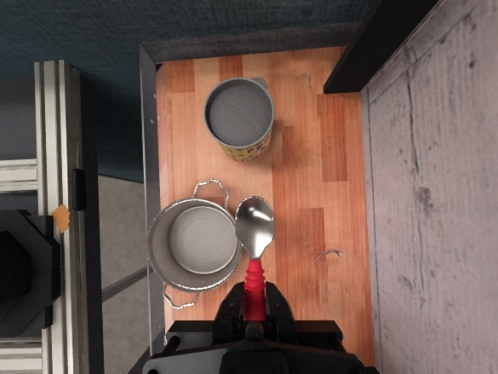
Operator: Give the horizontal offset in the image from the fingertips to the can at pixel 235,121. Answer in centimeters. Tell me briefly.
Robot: For the can at pixel 235,121: 2.0 cm to the left.
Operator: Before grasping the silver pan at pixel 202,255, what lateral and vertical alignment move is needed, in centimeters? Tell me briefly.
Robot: Adjust 7.0 cm to the left and 1.2 cm up.
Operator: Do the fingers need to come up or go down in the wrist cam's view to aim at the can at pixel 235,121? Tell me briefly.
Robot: Move up in the image.
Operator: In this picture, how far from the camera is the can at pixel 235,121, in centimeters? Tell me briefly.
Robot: I'd say 16.8 cm.
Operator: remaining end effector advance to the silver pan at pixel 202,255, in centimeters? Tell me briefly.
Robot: 7.6 cm from the fingertips.
